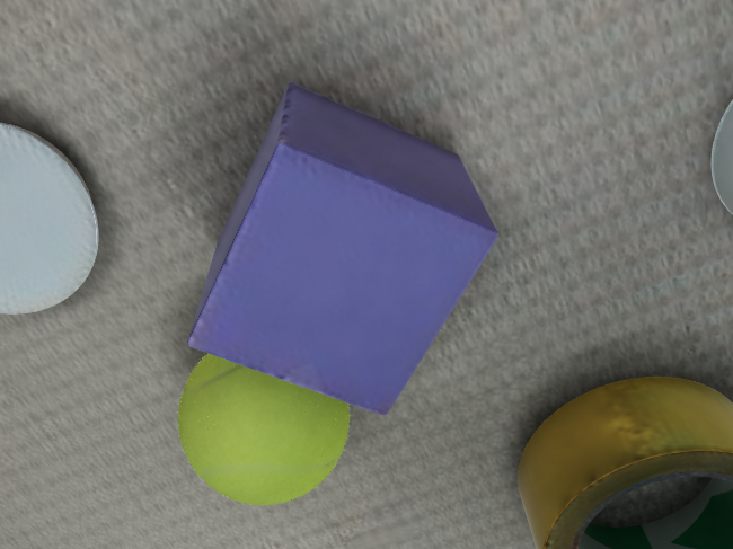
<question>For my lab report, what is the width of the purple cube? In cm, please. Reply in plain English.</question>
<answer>Maybe 7.4 cm.</answer>
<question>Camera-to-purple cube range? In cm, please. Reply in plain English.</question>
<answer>Estimated at 21.3 cm.</answer>
